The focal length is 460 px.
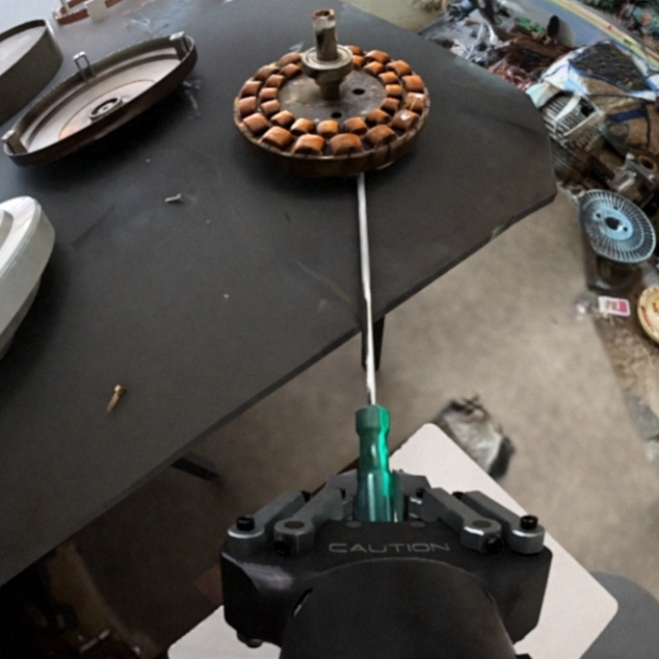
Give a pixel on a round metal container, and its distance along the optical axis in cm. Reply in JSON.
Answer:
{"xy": [3, 59], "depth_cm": 43.2}

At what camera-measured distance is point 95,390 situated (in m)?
0.266

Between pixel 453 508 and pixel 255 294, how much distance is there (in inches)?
7.77

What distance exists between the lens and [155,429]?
25.3 centimetres

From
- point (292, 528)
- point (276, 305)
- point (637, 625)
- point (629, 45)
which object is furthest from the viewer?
point (629, 45)

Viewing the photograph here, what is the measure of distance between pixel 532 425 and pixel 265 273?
865 mm

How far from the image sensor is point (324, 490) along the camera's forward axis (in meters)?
0.145

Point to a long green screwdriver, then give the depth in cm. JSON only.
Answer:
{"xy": [372, 417], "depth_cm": 22.2}

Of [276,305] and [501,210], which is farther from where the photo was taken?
[501,210]

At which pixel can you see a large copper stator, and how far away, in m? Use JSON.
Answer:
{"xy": [338, 108], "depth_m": 0.303}

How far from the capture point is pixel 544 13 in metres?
1.324

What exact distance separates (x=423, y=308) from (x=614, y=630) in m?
0.816

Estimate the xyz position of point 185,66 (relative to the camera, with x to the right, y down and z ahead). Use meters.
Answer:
(-0.123, -0.227, 0.334)

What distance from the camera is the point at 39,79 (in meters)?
0.432

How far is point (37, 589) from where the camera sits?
0.813 metres

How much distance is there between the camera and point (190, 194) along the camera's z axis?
0.331 meters

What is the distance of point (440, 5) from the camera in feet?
5.022

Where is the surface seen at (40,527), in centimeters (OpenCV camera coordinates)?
(-18.4, 12.1, 22.8)

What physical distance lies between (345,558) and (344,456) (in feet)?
2.859

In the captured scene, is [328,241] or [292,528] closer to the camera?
[292,528]
